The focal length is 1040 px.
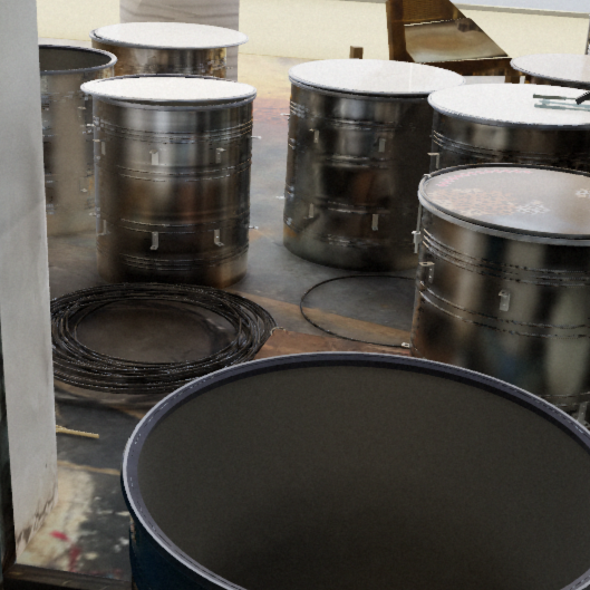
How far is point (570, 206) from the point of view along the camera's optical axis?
1734mm

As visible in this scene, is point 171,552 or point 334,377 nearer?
point 171,552

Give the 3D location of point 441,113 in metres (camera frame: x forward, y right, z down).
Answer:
(2.335, 0.329, -0.410)

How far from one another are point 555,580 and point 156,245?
154.7 cm

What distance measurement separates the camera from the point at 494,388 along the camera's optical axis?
3.622 ft

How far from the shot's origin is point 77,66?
10.045 ft

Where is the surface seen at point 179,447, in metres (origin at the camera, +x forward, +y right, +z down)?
(1.068, -0.119, 0.156)

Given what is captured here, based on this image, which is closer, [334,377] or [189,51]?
[334,377]

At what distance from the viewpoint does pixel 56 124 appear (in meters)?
2.743

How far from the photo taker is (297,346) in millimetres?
2204

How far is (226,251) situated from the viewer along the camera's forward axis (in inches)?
99.44

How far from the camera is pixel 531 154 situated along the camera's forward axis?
220.5 cm

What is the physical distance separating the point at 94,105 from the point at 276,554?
150.2 cm

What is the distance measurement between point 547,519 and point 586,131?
129.7 centimetres

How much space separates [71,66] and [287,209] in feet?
2.668

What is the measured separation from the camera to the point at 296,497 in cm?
120.8

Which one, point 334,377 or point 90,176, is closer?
point 334,377

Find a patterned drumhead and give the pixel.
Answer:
[581, 211]

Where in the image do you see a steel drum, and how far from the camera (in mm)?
(151, 186), 2399 mm
